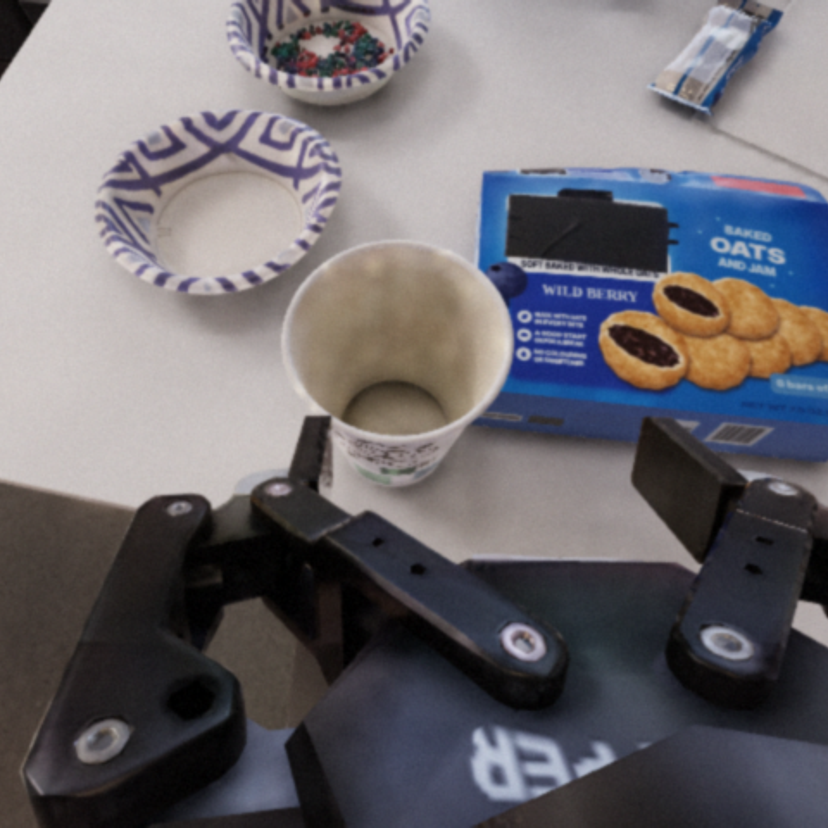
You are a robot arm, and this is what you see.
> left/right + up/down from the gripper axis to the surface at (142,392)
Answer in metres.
left by 0.168, down by 0.052
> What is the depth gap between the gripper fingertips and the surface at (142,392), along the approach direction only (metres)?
0.159
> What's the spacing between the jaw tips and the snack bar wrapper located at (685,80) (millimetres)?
386
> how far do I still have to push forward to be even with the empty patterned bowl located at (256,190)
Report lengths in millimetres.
267
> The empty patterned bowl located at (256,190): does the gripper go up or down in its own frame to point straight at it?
up
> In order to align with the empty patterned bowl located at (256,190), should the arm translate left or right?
left
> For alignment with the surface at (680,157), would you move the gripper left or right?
right
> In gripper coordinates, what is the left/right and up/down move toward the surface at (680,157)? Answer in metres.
right by 0.186, up by 0.078
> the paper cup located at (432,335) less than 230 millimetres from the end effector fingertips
Yes
